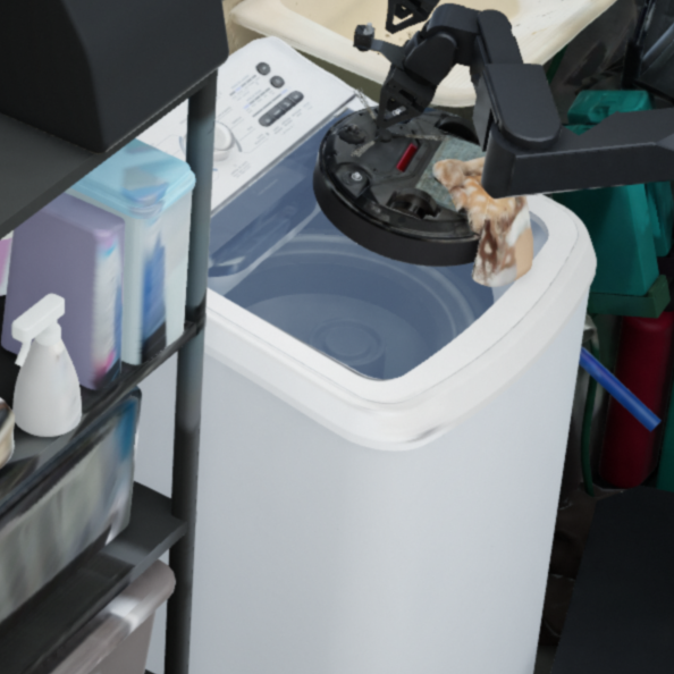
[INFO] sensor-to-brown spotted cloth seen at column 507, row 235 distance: 446 cm
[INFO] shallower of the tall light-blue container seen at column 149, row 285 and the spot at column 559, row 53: the tall light-blue container seen at column 149, row 285
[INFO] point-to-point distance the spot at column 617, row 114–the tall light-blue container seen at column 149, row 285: 67 cm
